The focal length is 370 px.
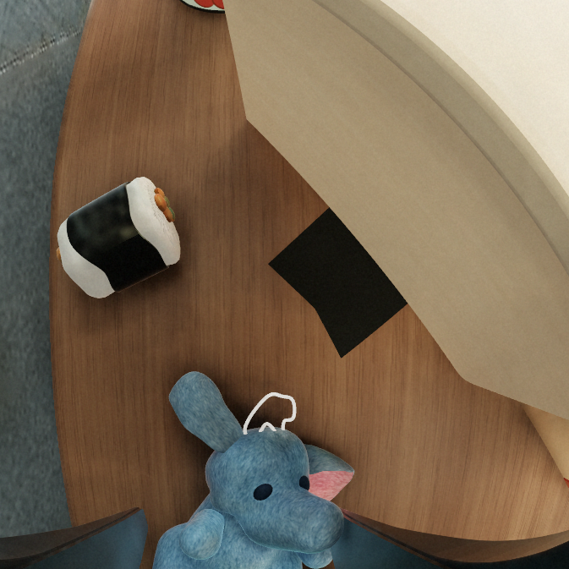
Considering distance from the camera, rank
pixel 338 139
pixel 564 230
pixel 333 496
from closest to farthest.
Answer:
pixel 564 230
pixel 338 139
pixel 333 496

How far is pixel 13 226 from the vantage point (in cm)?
11.1

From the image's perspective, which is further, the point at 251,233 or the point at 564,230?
the point at 251,233

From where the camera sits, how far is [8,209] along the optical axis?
0.354 feet

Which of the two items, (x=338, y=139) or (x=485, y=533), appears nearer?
(x=338, y=139)

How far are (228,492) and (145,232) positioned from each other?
0.268 ft

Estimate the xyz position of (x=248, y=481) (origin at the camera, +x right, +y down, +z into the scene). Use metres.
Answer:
(-0.009, 0.057, 0.097)

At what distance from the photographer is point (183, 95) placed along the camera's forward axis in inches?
5.41

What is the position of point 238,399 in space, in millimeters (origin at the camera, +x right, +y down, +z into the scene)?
(-16, 42, 129)

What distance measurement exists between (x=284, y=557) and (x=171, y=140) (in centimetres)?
16.2

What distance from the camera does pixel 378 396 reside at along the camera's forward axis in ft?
0.427

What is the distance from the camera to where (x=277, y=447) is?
105 millimetres

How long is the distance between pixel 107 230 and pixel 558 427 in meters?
0.173

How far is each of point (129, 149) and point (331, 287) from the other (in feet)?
0.318

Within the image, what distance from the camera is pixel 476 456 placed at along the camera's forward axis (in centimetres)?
12.9

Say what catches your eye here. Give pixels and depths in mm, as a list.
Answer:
- blue stuffed animal [276, 514]: 91 mm

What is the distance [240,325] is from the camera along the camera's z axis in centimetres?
13.1

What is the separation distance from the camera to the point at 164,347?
130 mm
